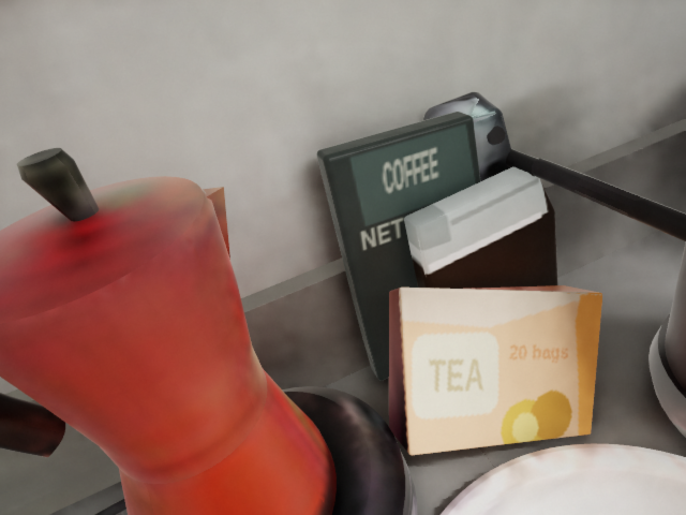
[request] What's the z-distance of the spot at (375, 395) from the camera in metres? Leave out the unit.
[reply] 0.368
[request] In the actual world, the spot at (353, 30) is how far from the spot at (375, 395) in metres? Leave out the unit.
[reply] 0.259
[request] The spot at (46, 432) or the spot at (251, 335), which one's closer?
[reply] spot at (46, 432)
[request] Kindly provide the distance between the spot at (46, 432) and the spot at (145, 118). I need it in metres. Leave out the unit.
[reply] 0.164
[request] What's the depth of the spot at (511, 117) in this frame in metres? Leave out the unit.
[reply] 0.354
